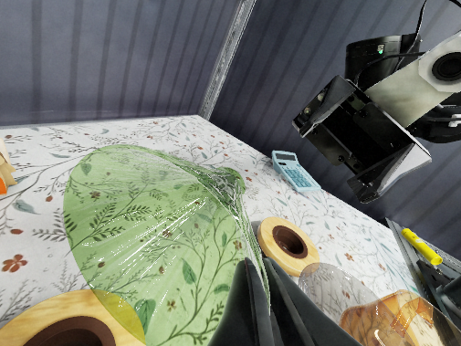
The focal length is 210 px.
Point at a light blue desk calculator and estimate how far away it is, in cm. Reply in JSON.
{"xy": [288, 166], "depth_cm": 60.8}
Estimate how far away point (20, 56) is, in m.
0.328
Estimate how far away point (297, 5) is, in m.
0.631
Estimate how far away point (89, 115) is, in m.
0.466
